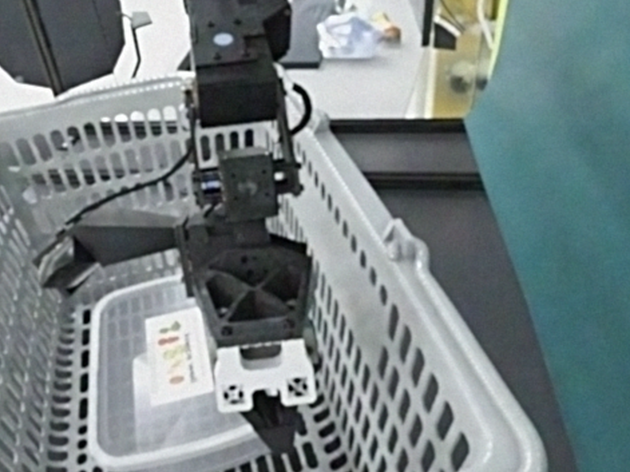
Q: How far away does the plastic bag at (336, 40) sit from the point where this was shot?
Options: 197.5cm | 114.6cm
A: 114.6cm
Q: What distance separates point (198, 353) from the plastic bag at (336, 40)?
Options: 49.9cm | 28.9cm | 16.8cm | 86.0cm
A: 86.0cm
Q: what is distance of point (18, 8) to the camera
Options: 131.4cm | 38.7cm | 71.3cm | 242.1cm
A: 131.4cm
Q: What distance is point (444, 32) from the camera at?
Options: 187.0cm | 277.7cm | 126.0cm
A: 126.0cm
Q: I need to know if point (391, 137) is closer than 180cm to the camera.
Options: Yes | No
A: Yes
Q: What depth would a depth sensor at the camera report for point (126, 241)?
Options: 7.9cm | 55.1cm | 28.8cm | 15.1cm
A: 28.8cm
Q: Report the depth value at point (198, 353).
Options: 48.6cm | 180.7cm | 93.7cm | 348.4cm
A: 48.6cm
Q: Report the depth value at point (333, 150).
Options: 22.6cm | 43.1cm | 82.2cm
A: 43.1cm
